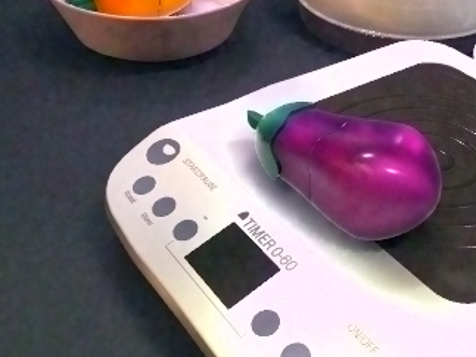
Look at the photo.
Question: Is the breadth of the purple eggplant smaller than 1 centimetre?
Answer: No

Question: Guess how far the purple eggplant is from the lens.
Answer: 20.0 centimetres

